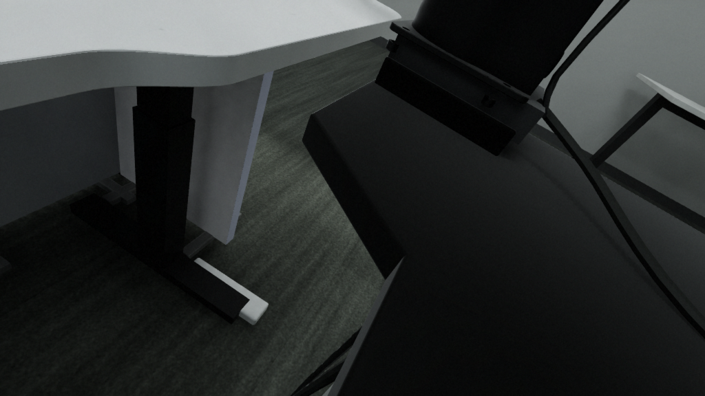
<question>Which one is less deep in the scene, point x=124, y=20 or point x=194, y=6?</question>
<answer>The nearer to the camera, of point x=124, y=20 and point x=194, y=6, is point x=124, y=20.</answer>
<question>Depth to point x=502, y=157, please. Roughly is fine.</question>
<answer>The range from the camera to point x=502, y=157 is 9 in.</answer>
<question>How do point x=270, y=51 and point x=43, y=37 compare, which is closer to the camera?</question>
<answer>Looking at point x=270, y=51 and point x=43, y=37, the camera sits closer to point x=43, y=37.</answer>
